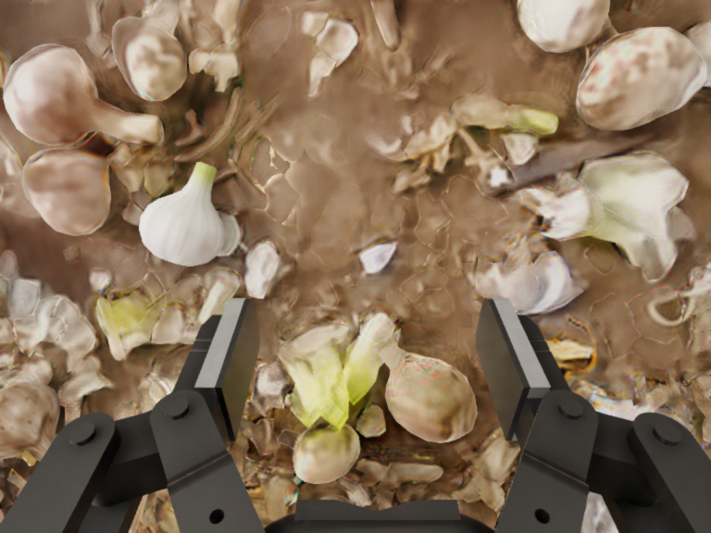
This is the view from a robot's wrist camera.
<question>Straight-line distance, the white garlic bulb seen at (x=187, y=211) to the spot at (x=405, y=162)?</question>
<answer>13.2 centimeters</answer>
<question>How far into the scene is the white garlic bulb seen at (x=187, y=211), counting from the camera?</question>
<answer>24.1 centimeters</answer>
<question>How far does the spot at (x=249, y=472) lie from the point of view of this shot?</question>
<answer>27.0 centimeters</answer>
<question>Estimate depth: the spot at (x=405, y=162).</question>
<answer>26.9 centimeters</answer>
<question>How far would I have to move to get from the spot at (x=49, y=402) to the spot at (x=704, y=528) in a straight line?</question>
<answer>32.6 centimeters</answer>
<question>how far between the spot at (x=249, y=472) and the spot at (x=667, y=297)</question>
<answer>26.7 centimeters</answer>
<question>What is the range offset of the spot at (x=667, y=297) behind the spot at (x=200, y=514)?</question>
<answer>16.6 centimeters</answer>
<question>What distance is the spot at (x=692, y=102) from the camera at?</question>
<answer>24.5 centimeters</answer>
